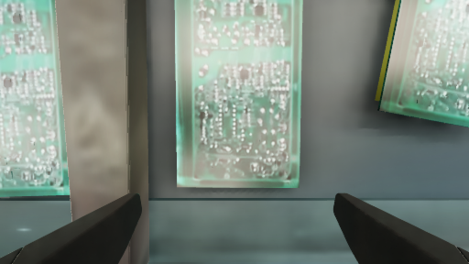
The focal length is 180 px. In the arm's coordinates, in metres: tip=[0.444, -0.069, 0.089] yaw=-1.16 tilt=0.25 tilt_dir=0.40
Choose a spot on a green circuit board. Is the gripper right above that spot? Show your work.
Green circuit board: pixel (222, 93)
Going straight down, the gripper lands at: (236, 177)
Offset right in the image ≈ -0.009 m
Offset up in the image ≈ 0.056 m
Image right, in the arm's axes = (cos(yaw), sin(yaw)) = (cos(-1.16), sin(-1.16)) = (0.399, -0.917)
Image up, in the arm's axes = (-sin(yaw), cos(yaw)) = (0.917, 0.399)
Move = offset right × image right + offset up × image up = -0.009 × (0.399, -0.917) + 0.056 × (0.917, 0.399) = (0.048, 0.031) m
New position = tip + move = (0.444, -0.069) + (0.048, 0.031) = (0.492, -0.038) m
Length of the move = √(0.048² + 0.031²) = 0.057 m
Lined up (within 0.02 m)? 0.057 ≥ 0.02, so no
